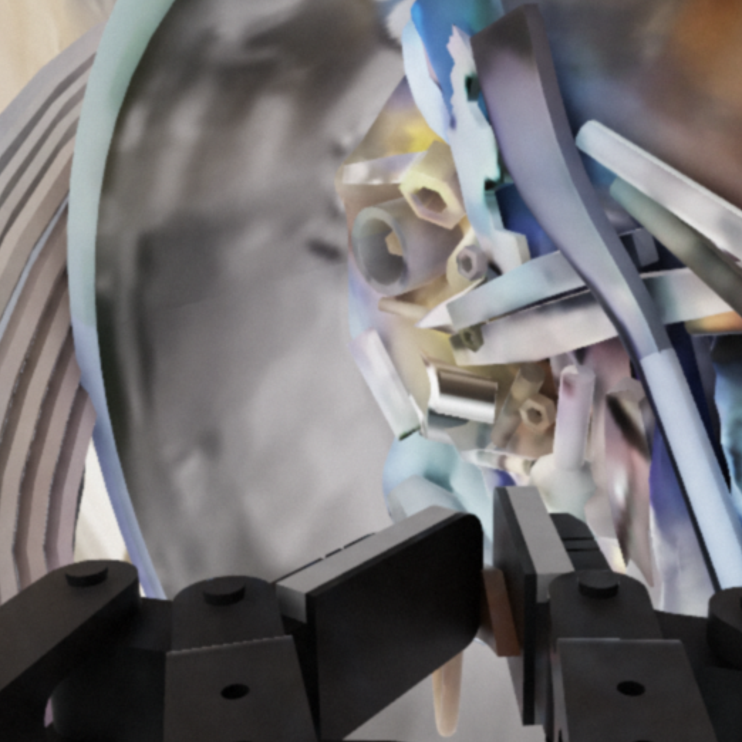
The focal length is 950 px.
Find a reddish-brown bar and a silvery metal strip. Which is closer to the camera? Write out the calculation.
Reddish-brown bar: at (492, 603), depth ≈ 13.5 cm
Silvery metal strip: at (528, 343), depth ≈ 26.0 cm
Compare the depths: 13.5 < 26.0
Closer: reddish-brown bar
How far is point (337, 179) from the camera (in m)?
0.312
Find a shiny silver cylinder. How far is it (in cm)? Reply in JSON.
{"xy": [471, 393], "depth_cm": 30.1}
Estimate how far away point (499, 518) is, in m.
0.149
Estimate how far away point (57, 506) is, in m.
0.289
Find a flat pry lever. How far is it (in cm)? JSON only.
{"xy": [553, 159], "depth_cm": 19.5}
